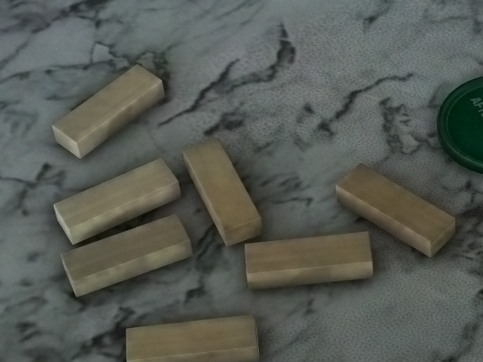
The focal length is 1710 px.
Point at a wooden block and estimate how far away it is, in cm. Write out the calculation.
Position in the image: (315, 260)
Opposite edges: (245, 266), (371, 254)
Apparent span = sqrt((371 - 245)^2 + (266 - 254)^2) = 127 px
Actual span ≈ 7.6 cm
Depth = focal length * actual span / apparent span = 1710 * 7.6 / 127 = 102.3 cm
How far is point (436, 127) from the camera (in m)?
1.108
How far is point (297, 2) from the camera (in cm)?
120.2
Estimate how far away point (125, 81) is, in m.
1.137
